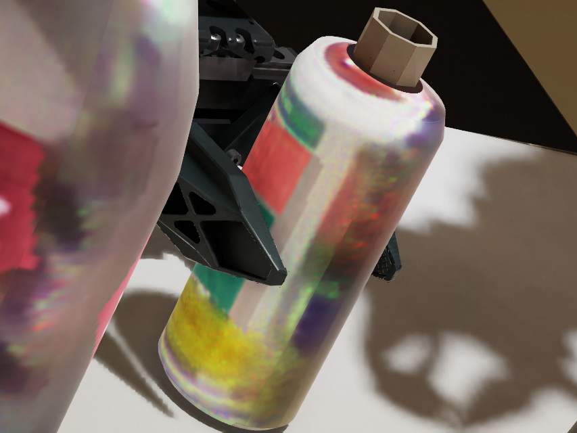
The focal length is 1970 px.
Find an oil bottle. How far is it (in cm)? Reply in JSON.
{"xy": [327, 149], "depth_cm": 52.1}
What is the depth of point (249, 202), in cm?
53.1
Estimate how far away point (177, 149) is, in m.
0.386
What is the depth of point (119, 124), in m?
0.368
